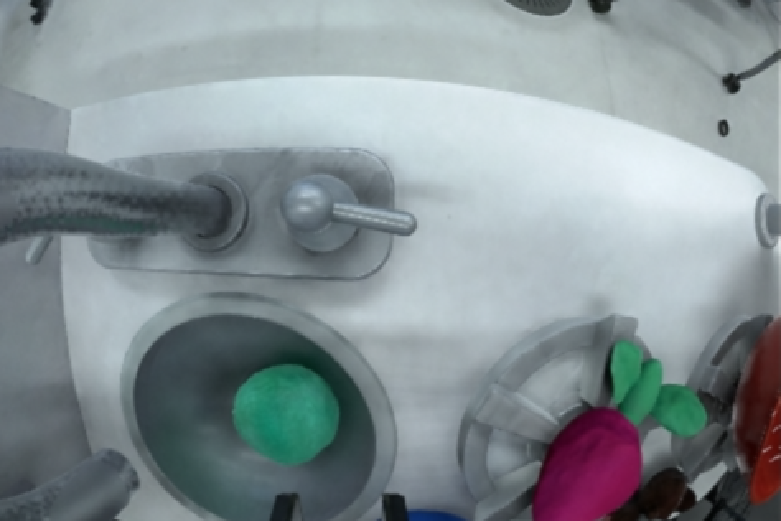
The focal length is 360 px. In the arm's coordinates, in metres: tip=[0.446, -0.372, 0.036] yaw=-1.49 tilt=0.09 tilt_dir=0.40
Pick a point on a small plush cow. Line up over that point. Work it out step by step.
Small plush cow: pixel (631, 518)
Going straight down, the gripper lands at: (353, 393)
Offset right in the image ≈ 0.195 m
Offset up in the image ≈ -0.092 m
Image right, in the arm's axes = (cos(yaw), sin(yaw)) = (cos(-1.49), sin(-1.49)) = (0.081, -0.997)
Image up, in the arm's axes = (-sin(yaw), cos(yaw)) = (0.997, 0.081)
Move = offset right · image right + offset up · image up = 0.195 · (0.081, -0.997) + (-0.092) · (0.997, 0.081) = (-0.076, -0.202) m
Target = tip + move = (0.446, -0.372) + (-0.076, -0.202) = (0.370, -0.574) m
Distance to move = √((-0.076)² + (-0.202)²) = 0.216 m
Lined up before the move (within 0.02 m)? 0.216 ≥ 0.02, so no
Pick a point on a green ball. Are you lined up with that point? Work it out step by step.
Green ball: pixel (295, 431)
Going straight down, the gripper lands at: (353, 393)
Offset right in the image ≈ -0.030 m
Offset up in the image ≈ -0.011 m
Image right, in the arm's axes = (cos(yaw), sin(yaw)) = (cos(-1.49), sin(-1.49)) = (0.081, -0.997)
Image up, in the arm's axes = (-sin(yaw), cos(yaw)) = (0.997, 0.081)
Move = offset right · image right + offset up · image up = -0.030 · (0.081, -0.997) + (-0.011) · (0.997, 0.081) = (-0.013, 0.029) m
Target = tip + move = (0.446, -0.372) + (-0.013, 0.029) = (0.433, -0.343) m
Distance to move = √((-0.013)² + 0.029²) = 0.032 m
Lined up (within 0.02 m)? 0.032 ≥ 0.02, so no
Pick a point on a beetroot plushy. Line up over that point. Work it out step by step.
Beetroot plushy: pixel (564, 498)
Going straight down, the gripper lands at: (353, 393)
Offset right in the image ≈ 0.096 m
Offset up in the image ≈ -0.017 m
Image right, in the arm's axes = (cos(yaw), sin(yaw)) = (cos(-1.49), sin(-1.49)) = (0.081, -0.997)
Image up, in the arm's axes = (-sin(yaw), cos(yaw)) = (0.997, 0.081)
Move = offset right · image right + offset up · image up = 0.096 · (0.081, -0.997) + (-0.017) · (0.997, 0.081) = (-0.009, -0.097) m
Target = tip + move = (0.446, -0.372) + (-0.009, -0.097) = (0.437, -0.469) m
Distance to move = √((-0.009)² + (-0.097)²) = 0.097 m
Lined up before the move (within 0.02 m)? 0.097 ≥ 0.02, so no
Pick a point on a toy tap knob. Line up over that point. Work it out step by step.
Toy tap knob: pixel (308, 216)
Going straight down, the gripper lands at: (353, 393)
Offset right in the image ≈ -0.008 m
Offset up in the image ≈ 0.098 m
Image right, in the arm's axes = (cos(yaw), sin(yaw)) = (cos(-1.49), sin(-1.49)) = (0.081, -0.997)
Image up, in the arm's axes = (-sin(yaw), cos(yaw)) = (0.997, 0.081)
Move = offset right · image right + offset up · image up = -0.008 · (0.081, -0.997) + 0.098 · (0.997, 0.081) = (0.097, 0.016) m
Target = tip + move = (0.446, -0.372) + (0.097, 0.016) = (0.543, -0.356) m
Distance to move = √(0.097² + 0.016²) = 0.098 m
Lined up before the move (within 0.02 m)? 0.098 ≥ 0.02, so no
